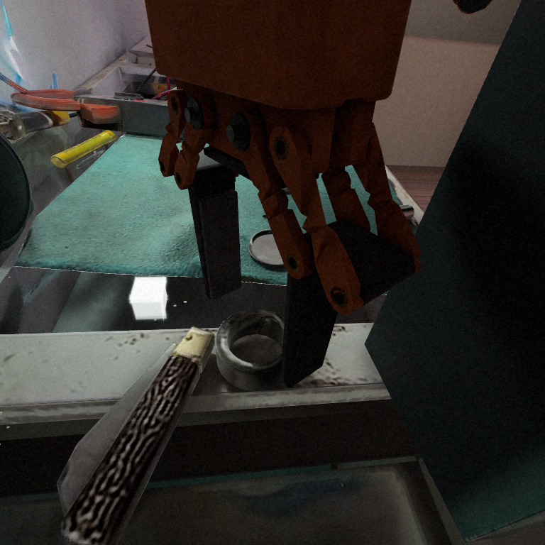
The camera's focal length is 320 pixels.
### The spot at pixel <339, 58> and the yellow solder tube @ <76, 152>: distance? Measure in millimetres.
360

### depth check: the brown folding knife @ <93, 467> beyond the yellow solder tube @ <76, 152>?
no

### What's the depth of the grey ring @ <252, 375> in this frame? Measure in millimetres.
157

